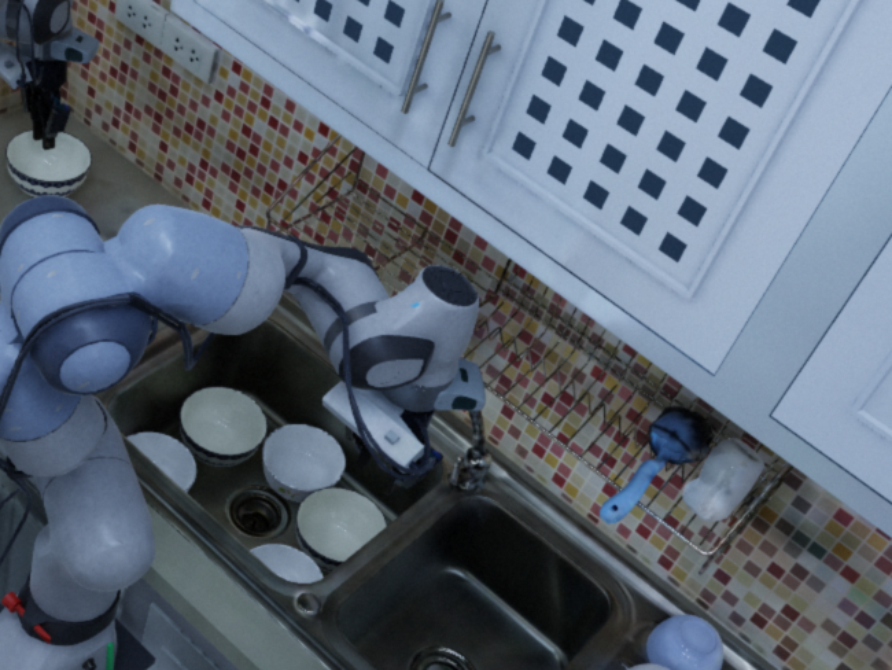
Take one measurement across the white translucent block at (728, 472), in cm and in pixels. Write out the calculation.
Real span ≈ 11.1 cm
Edge pixels: (697, 514), (749, 446)
Span in the image = √((749 − 697)² + (514 − 446)²) = 86 px
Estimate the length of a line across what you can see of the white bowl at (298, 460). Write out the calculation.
Real span ≈ 14.4 cm
Edge pixels: (264, 476), (337, 443)
Span in the image = √((337 − 264)² + (476 − 443)²) = 80 px
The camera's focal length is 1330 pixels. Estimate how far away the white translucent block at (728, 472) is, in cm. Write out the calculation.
Distance from the camera = focal length × real span ÷ span in the image = 1330 × 11.1 ÷ 86 = 171.7 cm
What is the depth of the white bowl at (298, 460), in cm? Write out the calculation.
Distance from the camera = focal length × real span ÷ span in the image = 1330 × 14.4 ÷ 80 = 239.4 cm
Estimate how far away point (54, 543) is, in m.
1.491
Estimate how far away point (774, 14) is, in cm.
122.1
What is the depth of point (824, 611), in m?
1.862
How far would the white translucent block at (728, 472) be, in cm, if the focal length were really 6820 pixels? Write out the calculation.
Distance from the camera = focal length × real span ÷ span in the image = 6820 × 11.1 ÷ 86 = 880.3 cm
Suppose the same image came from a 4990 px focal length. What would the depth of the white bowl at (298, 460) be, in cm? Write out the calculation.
Distance from the camera = focal length × real span ÷ span in the image = 4990 × 14.4 ÷ 80 = 898.2 cm
